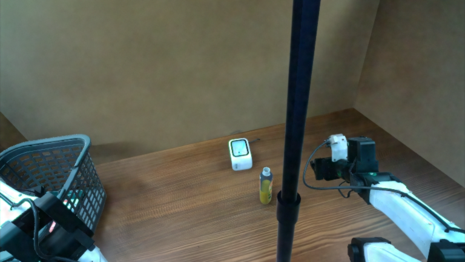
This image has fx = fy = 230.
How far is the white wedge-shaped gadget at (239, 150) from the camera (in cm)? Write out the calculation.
Real span ~ 13.9 cm
Edge pixels: (237, 138), (243, 169)
Span in the image = sqrt((243 - 237)**2 + (169 - 138)**2) = 32 px
Depth = focal length * real span / span in the image = 230 * 13.9 / 32 = 99.9 cm
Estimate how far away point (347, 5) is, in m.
0.985
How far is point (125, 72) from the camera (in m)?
0.898
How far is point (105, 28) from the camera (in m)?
0.795
